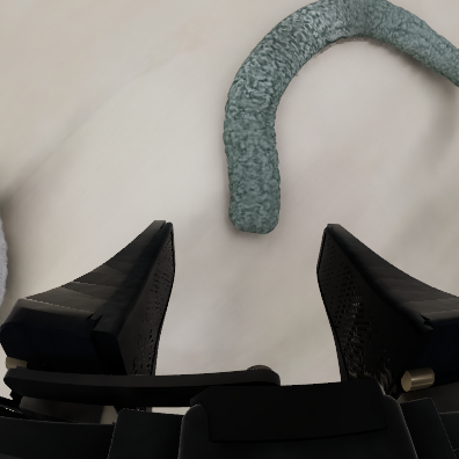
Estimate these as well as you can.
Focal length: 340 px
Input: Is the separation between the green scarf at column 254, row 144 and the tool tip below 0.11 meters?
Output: Yes
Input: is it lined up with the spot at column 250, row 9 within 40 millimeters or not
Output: No
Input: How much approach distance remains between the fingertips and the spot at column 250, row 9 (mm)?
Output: 154
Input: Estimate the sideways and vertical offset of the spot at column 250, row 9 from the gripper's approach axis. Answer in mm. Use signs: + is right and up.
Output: (7, 96)
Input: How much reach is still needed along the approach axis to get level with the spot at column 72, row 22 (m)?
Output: 0.144
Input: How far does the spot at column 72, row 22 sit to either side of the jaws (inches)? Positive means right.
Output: -4.9
